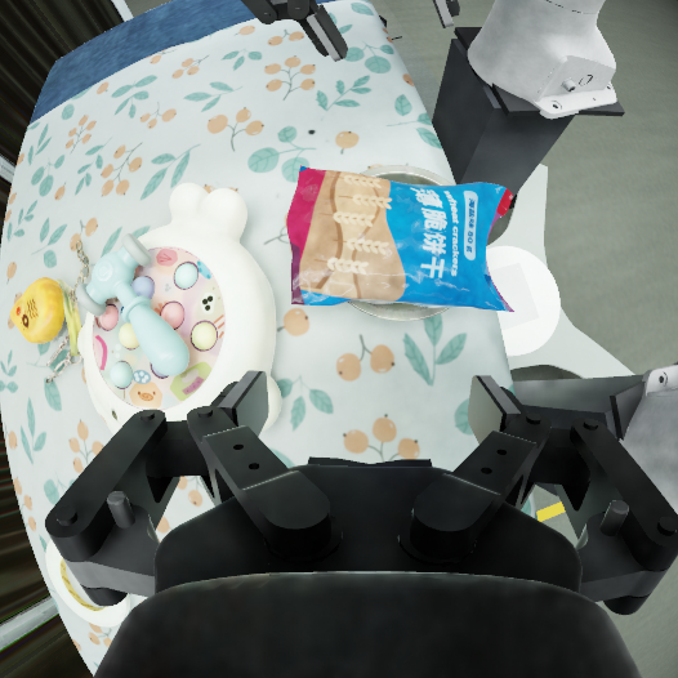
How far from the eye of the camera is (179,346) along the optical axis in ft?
0.836

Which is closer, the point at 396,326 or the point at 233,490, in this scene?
the point at 233,490

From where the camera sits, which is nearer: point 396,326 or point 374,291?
point 374,291

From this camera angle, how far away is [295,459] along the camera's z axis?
1.011 feet

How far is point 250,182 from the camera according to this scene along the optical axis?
0.344 metres

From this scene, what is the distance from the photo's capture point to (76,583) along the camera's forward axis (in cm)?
30.3

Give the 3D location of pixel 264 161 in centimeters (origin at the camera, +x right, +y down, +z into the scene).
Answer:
(-8.0, -18.3, 34.5)

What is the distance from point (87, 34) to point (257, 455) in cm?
106.4

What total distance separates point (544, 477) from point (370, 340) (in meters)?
0.226

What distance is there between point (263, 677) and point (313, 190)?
28.6 cm

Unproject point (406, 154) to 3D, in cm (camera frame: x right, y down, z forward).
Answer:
(6.6, -18.6, 33.1)

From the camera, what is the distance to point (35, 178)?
0.376m

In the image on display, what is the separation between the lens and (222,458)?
7.7cm

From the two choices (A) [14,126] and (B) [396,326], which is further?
(A) [14,126]

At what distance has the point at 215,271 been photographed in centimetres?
28.4

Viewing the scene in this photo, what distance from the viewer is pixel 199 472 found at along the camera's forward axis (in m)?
0.105

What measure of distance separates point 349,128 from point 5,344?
512 millimetres
